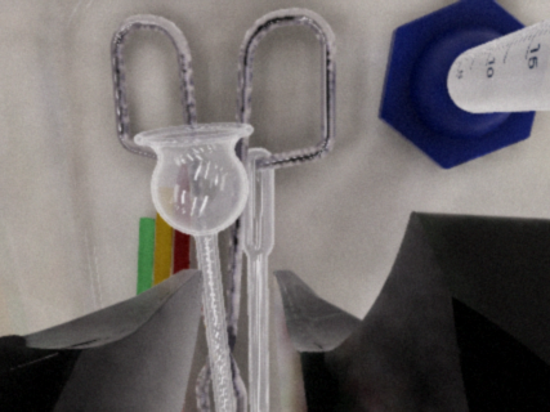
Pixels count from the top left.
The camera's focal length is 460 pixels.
**Question:** distance from camera to the glass thistle funnel near (x=208, y=200) (mm)? Format: JSON
**Answer:** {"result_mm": 128}

**Question:** In terms of distance to the camera, which is greater: the clear measuring cylinder near (x=495, y=81) or the surface at (x=169, y=34)? Format: JSON
**Answer:** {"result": "surface at (x=169, y=34)"}

**Question:** Of the surface at (x=415, y=157) and the surface at (x=312, y=331), which is a longer way from the camera? Format: JSON
**Answer:** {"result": "surface at (x=415, y=157)"}

**Question:** Compute the depth of the surface at (x=40, y=18) in camera coordinates. In mm, please. Format: JSON
**Answer:** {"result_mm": 151}

**Question:** What is the depth value of the surface at (x=350, y=308) (mm)? Format: JSON
**Answer:** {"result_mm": 175}

**Question:** Not the pixel distance, the real one: how far is the surface at (x=40, y=18) from the clear measuring cylinder near (x=495, y=81) (mm)? Format: JSON
**Answer:** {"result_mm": 141}

